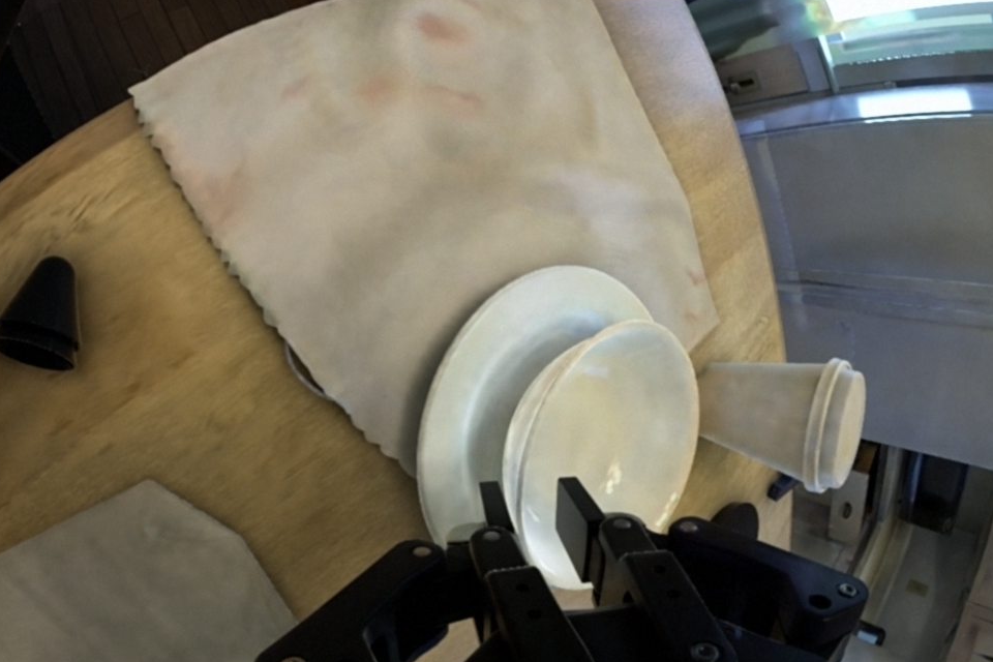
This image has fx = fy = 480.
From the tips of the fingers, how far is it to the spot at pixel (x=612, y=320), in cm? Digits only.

12.8

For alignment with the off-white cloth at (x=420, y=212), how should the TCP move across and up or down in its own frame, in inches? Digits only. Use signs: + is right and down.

-1.5, -4.3

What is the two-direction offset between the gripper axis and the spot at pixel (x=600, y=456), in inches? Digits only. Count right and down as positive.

+2.6, +0.7

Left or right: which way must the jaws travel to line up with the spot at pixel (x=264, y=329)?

left

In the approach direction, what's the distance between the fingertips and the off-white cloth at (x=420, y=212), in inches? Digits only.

2.3

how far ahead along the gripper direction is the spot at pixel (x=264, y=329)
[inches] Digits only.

1.1

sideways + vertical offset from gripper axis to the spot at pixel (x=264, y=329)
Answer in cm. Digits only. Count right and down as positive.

-9.9, -6.1

